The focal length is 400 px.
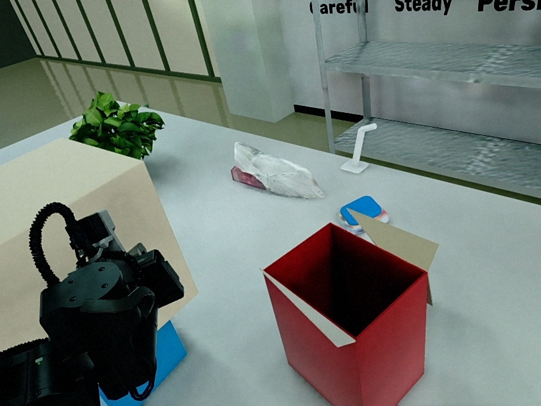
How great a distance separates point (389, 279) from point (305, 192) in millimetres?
626

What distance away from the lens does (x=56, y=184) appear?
0.62 meters

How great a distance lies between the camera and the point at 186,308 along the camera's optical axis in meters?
0.98

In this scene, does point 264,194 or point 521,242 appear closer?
point 521,242

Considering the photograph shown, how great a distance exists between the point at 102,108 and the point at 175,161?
0.34 m

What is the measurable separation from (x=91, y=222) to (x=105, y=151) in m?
0.30

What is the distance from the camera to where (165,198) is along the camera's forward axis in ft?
4.72

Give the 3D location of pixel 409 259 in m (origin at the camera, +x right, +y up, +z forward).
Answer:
(0.218, -0.088, 0.621)

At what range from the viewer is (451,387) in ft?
2.27

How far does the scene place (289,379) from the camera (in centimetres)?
76.8

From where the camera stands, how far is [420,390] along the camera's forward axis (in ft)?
2.30

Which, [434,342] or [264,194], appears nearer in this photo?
[434,342]

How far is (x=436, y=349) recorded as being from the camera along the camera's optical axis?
2.482ft

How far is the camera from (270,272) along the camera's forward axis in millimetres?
664

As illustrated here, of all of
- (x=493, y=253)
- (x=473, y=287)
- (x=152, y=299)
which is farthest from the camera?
(x=493, y=253)

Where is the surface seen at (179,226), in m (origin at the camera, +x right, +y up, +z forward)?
(-0.286, -0.073, 1.277)

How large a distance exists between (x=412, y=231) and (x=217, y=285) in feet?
1.72
